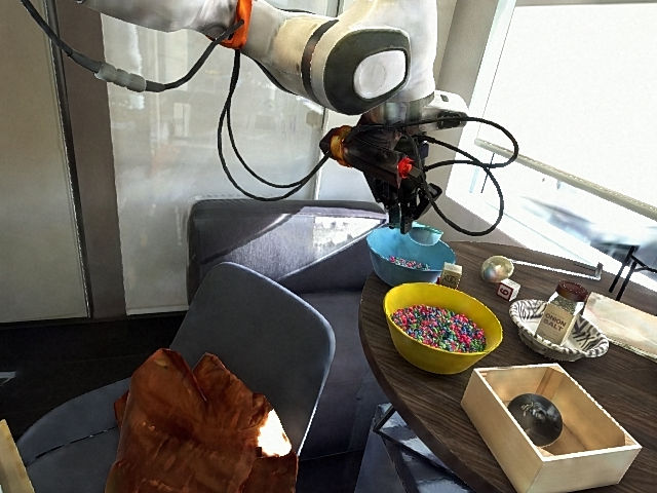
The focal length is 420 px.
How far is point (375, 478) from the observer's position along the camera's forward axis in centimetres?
110.7

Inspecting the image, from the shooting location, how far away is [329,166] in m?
2.149

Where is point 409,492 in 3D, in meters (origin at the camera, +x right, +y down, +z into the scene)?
(0.178, 0.545, 0.932)

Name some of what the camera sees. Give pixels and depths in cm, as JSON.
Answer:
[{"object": "teal spoon", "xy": [424, 237], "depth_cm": 73.0}, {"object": "yellow bowl", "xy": [473, 309], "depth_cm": 67.3}, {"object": "black white patterned bowl", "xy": [524, 316], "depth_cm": 74.1}, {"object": "number block", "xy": [511, 288], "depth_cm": 80.6}]

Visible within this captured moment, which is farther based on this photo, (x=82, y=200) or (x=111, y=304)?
(x=111, y=304)

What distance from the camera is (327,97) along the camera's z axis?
0.455 metres

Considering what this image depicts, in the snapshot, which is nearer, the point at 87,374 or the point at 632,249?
the point at 632,249

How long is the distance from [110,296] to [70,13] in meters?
1.227

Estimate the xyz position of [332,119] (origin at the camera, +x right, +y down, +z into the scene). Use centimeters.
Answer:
(1.7, -61.5, 204.0)

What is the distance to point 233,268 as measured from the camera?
126.3 cm

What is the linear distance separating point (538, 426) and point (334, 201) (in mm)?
1632

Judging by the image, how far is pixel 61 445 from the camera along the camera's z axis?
3.636 feet

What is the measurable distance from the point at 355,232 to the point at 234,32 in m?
1.538

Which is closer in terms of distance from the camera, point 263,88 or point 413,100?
point 413,100

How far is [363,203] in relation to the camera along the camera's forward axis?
2085 mm

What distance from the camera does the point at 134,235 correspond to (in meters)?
1.988

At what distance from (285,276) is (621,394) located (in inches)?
55.59

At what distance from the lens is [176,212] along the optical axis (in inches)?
78.72
